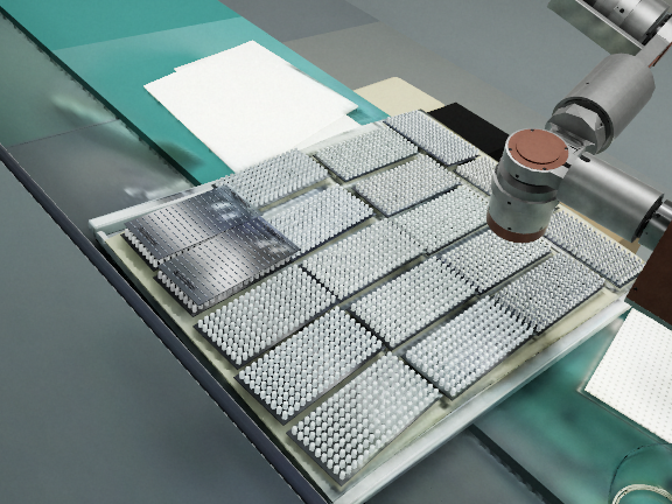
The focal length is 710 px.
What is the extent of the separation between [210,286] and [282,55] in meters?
0.636

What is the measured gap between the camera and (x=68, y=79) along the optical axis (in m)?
1.074

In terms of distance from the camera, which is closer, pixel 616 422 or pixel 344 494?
pixel 344 494

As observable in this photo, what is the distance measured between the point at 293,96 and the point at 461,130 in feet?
3.791

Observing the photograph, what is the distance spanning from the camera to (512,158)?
673 mm

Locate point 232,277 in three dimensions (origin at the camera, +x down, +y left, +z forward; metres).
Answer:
(0.026, 0.105, 0.729)

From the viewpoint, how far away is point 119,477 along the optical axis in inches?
22.15

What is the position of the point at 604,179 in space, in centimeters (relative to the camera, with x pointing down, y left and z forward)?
(-6.5, -24.1, 63.4)

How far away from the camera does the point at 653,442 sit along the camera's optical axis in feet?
2.329

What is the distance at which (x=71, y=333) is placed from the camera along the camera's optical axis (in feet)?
2.178

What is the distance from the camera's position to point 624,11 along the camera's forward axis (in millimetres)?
846

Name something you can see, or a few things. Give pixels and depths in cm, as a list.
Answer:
- white paper [212,93]: 108.2 cm

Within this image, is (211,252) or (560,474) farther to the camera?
(211,252)

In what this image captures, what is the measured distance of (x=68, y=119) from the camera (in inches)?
39.17

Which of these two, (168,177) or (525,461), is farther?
(168,177)

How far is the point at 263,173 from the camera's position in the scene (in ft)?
2.900

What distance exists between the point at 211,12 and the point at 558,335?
2.950 feet

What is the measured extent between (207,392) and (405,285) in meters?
0.249
